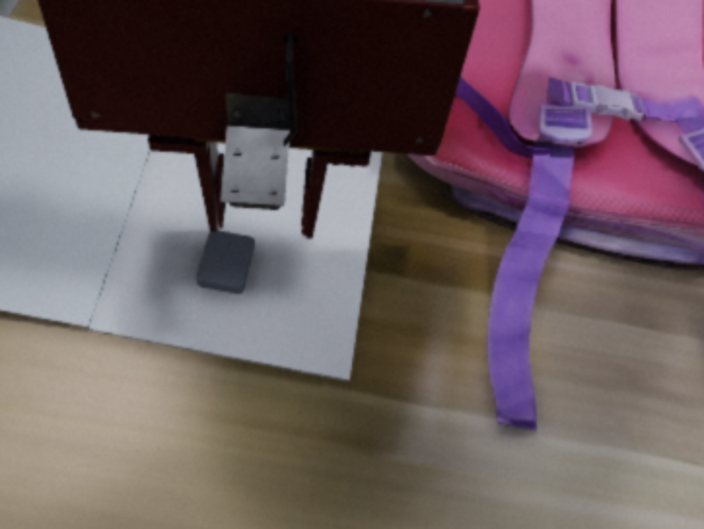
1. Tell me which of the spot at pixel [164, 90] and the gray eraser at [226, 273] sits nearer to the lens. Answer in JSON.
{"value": "spot at pixel [164, 90]"}
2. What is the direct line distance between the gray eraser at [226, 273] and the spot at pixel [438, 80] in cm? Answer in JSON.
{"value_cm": 19}
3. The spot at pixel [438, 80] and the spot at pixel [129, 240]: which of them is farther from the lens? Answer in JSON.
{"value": "spot at pixel [129, 240]"}
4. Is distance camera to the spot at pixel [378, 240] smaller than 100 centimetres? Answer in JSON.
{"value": true}
